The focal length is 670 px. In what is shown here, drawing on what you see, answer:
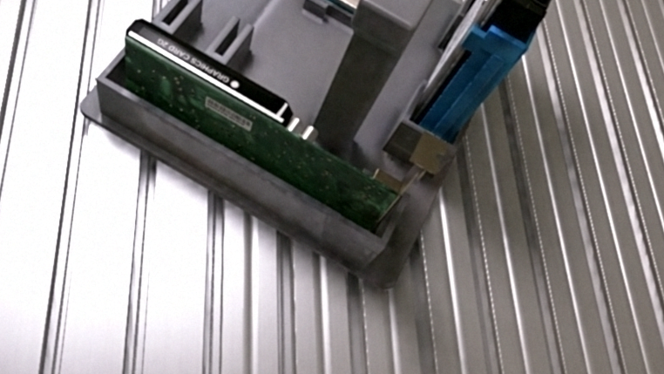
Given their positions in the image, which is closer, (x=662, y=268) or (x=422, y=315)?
(x=422, y=315)

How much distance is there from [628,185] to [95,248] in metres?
0.346

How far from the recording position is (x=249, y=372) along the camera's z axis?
0.353 m

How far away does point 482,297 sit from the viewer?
1.348 ft

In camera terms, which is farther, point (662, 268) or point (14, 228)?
point (662, 268)

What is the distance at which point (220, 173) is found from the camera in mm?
369

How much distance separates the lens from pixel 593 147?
460 mm

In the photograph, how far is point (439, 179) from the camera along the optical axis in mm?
415

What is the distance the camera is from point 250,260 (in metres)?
0.375

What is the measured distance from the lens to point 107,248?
358mm

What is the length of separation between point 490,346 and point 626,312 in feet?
0.295

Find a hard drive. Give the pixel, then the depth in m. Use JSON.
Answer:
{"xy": [481, 34], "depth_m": 0.307}

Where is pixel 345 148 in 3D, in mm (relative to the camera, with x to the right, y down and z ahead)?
(8, -23, 401)

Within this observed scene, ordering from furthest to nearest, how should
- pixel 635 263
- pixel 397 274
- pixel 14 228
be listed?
pixel 635 263
pixel 397 274
pixel 14 228

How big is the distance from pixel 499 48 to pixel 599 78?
22.8 centimetres

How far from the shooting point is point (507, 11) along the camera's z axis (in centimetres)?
29.2

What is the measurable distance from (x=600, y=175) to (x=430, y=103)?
155 millimetres

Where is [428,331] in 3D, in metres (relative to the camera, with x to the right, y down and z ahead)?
(0.056, 0.083, 0.393)
